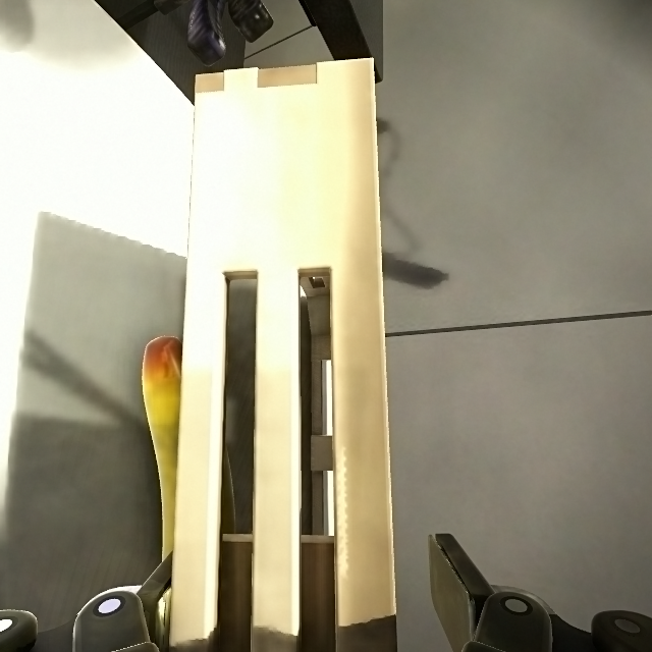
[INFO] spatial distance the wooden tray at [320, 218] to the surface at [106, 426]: 153 millimeters.
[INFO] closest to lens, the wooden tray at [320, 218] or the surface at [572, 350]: The wooden tray at [320, 218].
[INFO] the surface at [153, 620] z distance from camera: 88 millimeters.
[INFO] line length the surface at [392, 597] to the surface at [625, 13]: 1438 millimeters.
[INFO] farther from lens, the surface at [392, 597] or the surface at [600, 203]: The surface at [600, 203].
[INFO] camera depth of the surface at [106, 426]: 186 millimeters.
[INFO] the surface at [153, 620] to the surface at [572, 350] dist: 988 millimeters.
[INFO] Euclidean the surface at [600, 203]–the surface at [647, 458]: 572 millimeters.
